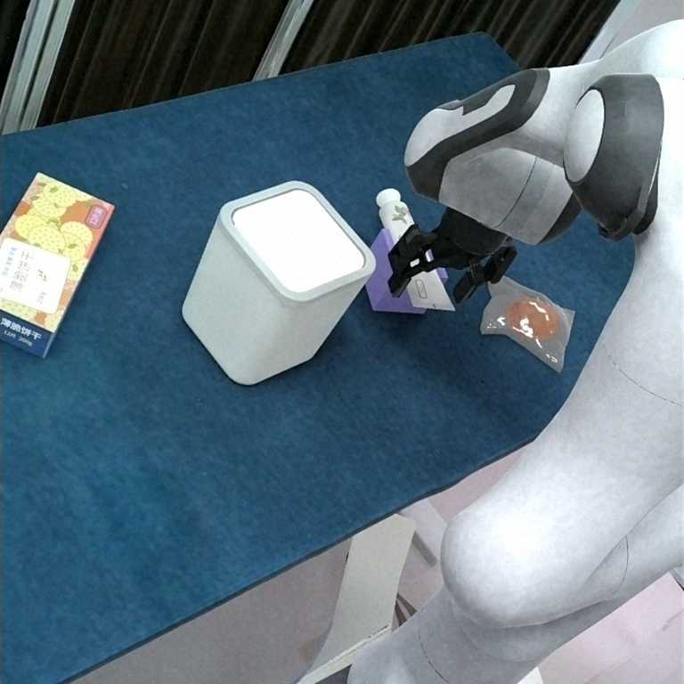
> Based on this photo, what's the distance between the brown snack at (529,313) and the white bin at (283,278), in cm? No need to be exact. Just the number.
45
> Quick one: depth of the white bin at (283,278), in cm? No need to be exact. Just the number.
144
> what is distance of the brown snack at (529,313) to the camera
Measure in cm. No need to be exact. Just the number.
177
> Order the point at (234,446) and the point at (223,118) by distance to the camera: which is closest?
point at (234,446)
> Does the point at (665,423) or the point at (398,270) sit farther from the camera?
point at (398,270)
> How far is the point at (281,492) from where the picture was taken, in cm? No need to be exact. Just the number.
149
